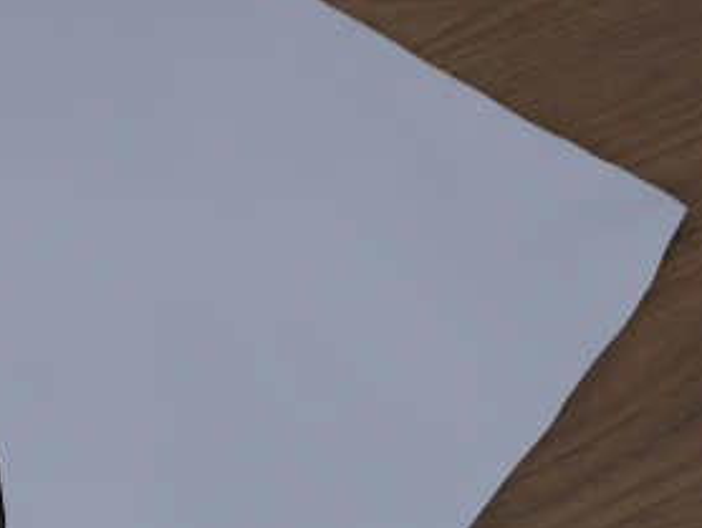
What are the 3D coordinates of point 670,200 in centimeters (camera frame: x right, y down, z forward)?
(10.6, -2.1, 36.7)

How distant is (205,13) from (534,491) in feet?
0.740

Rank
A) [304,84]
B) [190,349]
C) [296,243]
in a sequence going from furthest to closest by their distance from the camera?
[304,84]
[296,243]
[190,349]

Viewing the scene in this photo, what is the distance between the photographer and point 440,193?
0.378m

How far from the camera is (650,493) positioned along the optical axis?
31.9 centimetres

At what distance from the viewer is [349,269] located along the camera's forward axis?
36.1 cm

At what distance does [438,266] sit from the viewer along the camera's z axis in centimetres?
36.0

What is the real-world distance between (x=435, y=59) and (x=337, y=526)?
19.0cm

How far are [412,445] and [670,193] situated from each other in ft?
0.437

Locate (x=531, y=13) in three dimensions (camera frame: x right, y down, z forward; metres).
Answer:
(0.071, -0.099, 0.433)

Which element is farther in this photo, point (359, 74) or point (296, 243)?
point (359, 74)

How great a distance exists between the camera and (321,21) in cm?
42.7

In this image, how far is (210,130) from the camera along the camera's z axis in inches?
15.60

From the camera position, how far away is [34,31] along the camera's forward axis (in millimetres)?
424

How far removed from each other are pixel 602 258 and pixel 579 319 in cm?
2.5

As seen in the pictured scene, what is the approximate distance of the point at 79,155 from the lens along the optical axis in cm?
38.4

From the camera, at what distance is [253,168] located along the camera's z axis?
0.386 m

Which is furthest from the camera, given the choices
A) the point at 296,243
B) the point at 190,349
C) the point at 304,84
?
the point at 304,84

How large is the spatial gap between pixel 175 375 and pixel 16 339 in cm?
5.3

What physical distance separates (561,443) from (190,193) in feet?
0.491

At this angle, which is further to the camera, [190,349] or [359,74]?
[359,74]

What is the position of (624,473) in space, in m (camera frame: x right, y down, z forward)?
(0.079, 0.060, 0.323)
